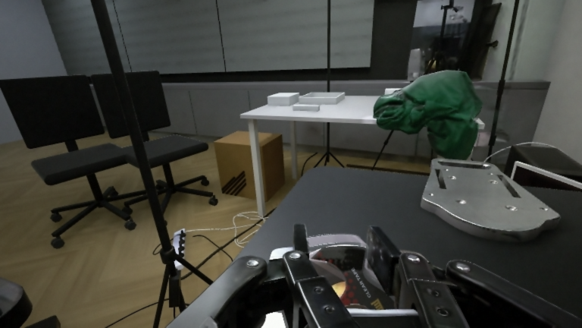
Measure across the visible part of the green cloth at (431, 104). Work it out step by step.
Real size: about 42.0 cm
Opposite edges: (400, 89), (478, 126)
Apparent size = sqrt((478 - 400)^2 + (126 - 89)^2) = 86 px
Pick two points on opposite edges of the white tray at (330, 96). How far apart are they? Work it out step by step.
Real size: about 32.6 cm
Opposite edges: (298, 98), (343, 98)
Apparent size = 343 - 298 = 45 px
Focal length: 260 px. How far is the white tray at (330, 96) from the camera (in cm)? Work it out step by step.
Depth = focal length * real size / apparent size = 260 * 32.6 / 45 = 188.4 cm
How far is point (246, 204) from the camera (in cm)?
197.7
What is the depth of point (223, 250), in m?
1.495
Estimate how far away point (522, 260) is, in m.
0.342
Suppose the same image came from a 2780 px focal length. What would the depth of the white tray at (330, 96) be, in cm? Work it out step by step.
Depth = focal length * real size / apparent size = 2780 * 32.6 / 45 = 2014.0 cm
